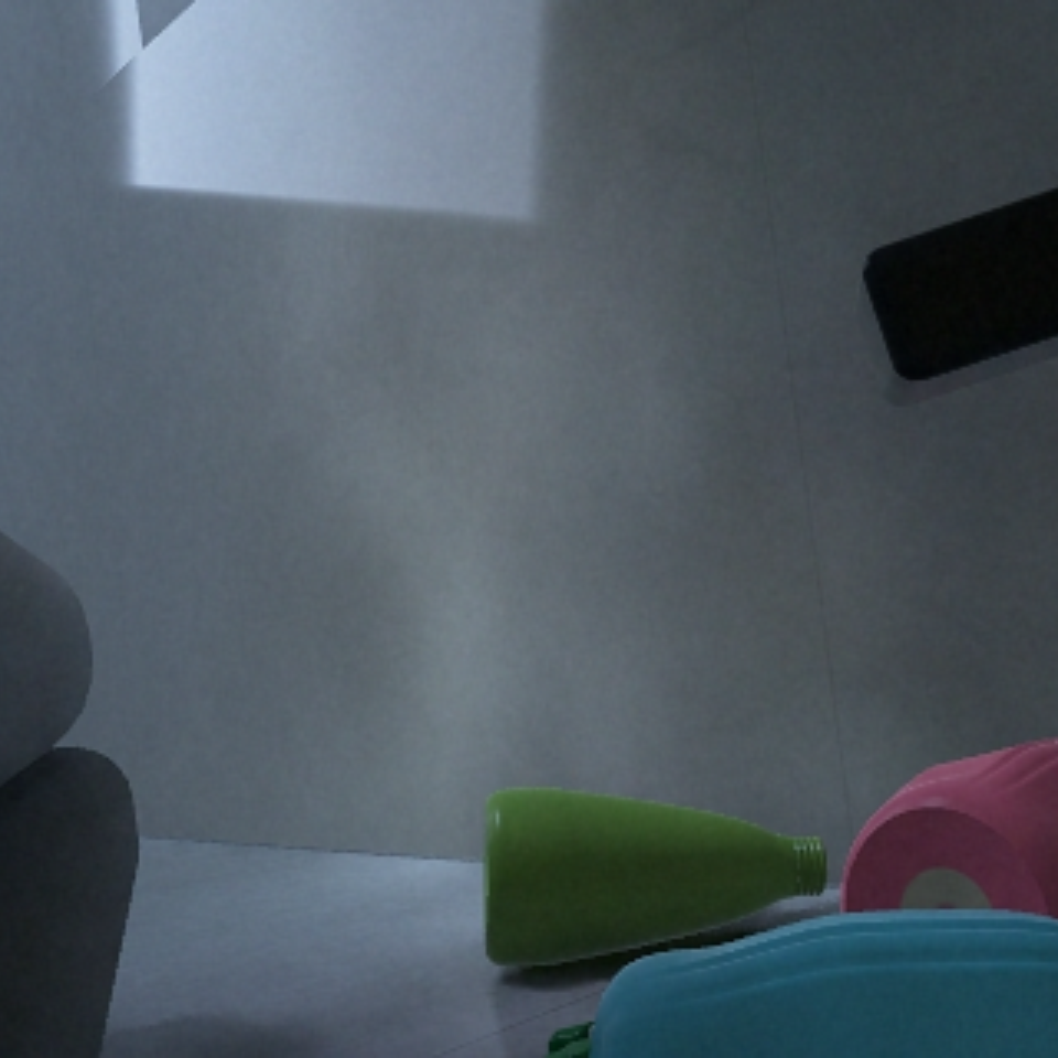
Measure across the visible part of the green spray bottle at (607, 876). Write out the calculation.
Actual size ≈ 14.5 cm
Edge pixels: (482, 876), (825, 876)
Apparent size = 825 − 482 = 343 px
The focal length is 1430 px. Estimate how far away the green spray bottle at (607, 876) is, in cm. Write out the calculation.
Distance = focal length × actual size / apparent size = 1430 × 14.5 / 343 = 60.5 cm
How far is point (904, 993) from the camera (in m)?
0.225
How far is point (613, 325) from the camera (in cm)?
74.4
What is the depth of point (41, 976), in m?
0.225
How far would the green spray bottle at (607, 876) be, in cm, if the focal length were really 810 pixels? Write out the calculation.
Distance = focal length × actual size / apparent size = 810 × 14.5 / 343 = 34.2 cm
